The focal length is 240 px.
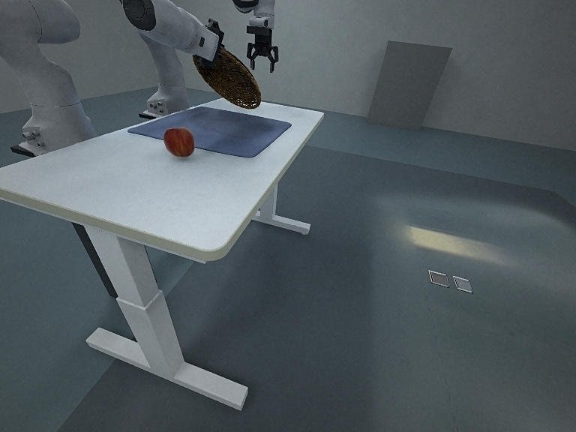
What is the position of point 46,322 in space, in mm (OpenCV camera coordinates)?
(-1007, 443, 1021)

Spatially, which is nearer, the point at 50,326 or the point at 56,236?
the point at 50,326

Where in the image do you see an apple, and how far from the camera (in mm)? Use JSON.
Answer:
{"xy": [175, 146], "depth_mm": 602}

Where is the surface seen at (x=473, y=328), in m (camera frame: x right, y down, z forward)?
(0.907, 0.552, 1.195)

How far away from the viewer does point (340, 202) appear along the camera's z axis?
6.721 feet

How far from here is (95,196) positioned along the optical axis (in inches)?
18.60

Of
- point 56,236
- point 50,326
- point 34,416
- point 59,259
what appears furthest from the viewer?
point 56,236

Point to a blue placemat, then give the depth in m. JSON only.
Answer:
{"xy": [209, 126], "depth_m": 0.872}

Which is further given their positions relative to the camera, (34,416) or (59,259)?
(59,259)

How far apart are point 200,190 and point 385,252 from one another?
1.374 metres

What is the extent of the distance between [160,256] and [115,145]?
847mm

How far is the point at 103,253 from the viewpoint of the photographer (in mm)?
530

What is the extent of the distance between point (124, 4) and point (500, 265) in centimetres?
217.5

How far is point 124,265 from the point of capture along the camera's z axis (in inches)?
20.96

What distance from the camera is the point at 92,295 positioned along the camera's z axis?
114.1 cm

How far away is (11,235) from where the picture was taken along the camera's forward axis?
138.7 centimetres

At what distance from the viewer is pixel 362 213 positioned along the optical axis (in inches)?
76.41

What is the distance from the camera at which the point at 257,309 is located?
116.5 centimetres

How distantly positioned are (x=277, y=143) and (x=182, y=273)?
2.932 feet
